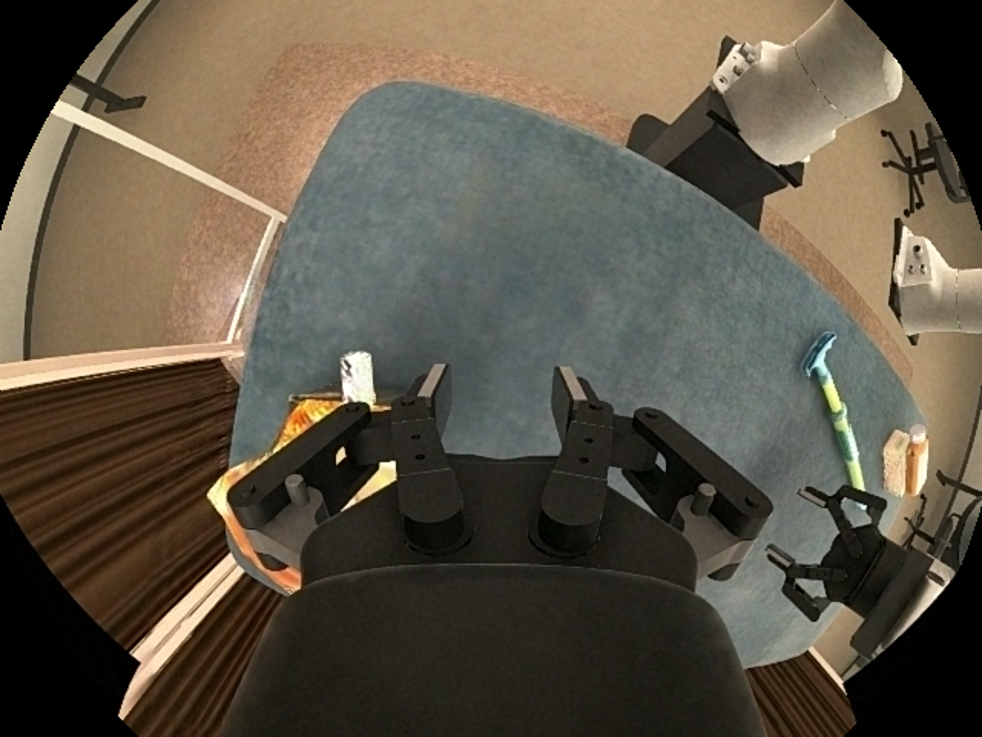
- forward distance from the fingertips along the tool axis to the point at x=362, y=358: 19 mm
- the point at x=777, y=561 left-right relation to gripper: Right
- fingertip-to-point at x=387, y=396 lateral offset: 102 mm left
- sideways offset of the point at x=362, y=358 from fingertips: 72 mm left
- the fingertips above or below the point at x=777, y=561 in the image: Above
